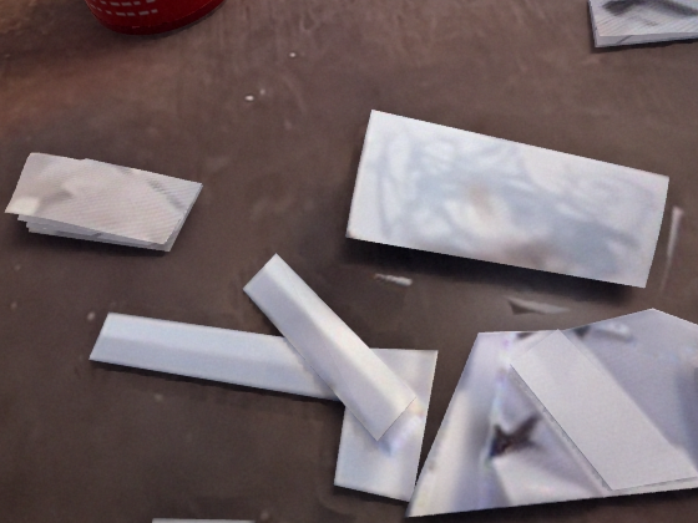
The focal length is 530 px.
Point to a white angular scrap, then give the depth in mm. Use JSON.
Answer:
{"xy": [662, 354], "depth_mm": 127}

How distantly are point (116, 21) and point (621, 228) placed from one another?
19.1cm

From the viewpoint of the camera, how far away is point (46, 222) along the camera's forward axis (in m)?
0.161

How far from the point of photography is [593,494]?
4.34 inches

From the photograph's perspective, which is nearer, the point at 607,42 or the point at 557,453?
the point at 557,453

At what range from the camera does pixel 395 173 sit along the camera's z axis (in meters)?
0.149

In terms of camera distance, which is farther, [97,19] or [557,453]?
[97,19]

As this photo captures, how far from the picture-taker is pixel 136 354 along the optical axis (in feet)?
0.465

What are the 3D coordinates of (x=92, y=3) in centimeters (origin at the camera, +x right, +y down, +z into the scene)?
(-9.8, -9.9, 20.1)

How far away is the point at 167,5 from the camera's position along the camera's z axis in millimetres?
197

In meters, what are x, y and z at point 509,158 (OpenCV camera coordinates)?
(0.044, -0.028, 0.146)

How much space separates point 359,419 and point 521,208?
0.068 m

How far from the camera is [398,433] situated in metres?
0.125

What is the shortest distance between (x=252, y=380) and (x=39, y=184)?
9.6 centimetres

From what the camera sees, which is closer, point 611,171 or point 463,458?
point 463,458

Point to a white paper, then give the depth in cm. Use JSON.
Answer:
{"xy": [552, 224], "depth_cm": 13.7}

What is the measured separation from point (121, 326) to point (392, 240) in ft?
0.256

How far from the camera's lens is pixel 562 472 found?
11.3 cm

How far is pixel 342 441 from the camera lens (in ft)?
0.407
